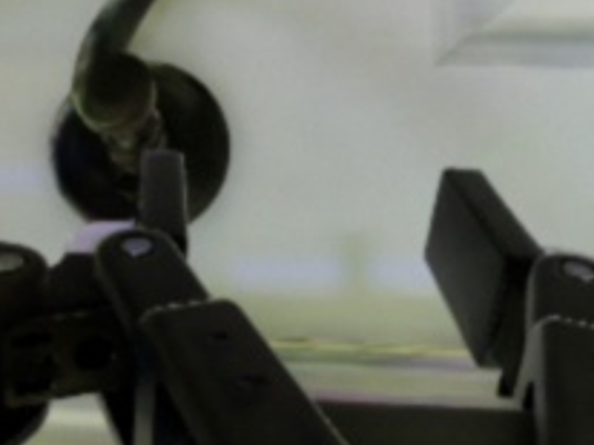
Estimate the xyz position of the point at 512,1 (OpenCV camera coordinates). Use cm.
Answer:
(7.8, -8.2, 32.2)

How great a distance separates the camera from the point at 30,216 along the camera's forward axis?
28.6 centimetres

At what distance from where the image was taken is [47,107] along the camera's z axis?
0.296 metres

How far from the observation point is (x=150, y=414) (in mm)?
100

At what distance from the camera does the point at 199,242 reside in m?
0.287

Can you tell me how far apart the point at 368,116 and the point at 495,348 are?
169mm

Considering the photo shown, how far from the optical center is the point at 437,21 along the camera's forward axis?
12.36 inches

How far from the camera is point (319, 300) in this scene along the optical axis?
0.934 ft

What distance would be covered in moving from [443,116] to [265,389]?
9.10 inches

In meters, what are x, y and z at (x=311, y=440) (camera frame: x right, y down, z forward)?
(0.001, 0.021, 0.080)

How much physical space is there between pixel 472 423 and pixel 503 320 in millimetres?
45

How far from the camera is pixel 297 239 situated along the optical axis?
0.950 feet

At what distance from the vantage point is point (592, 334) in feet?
0.352

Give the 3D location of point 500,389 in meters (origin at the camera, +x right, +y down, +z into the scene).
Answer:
(0.032, 0.026, 0.139)

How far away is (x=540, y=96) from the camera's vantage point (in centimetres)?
30.7
